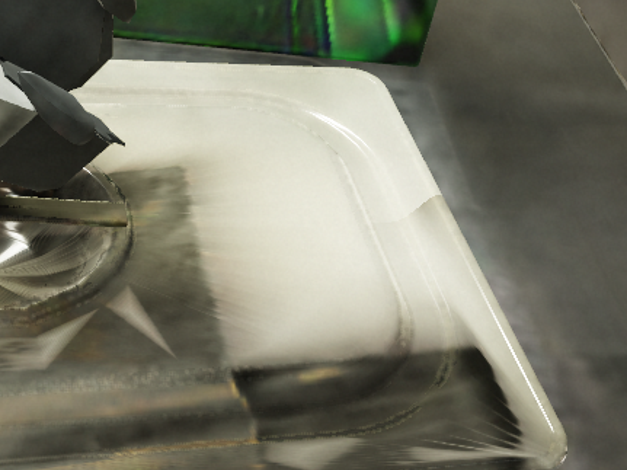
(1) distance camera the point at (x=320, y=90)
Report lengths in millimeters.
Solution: 334 mm, roughly.
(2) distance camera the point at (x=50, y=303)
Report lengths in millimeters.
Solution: 231 mm, roughly.
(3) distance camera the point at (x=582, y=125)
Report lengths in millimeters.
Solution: 385 mm, roughly.
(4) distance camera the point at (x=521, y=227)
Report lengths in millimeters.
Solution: 328 mm, roughly.
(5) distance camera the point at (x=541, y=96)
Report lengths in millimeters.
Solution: 396 mm, roughly.
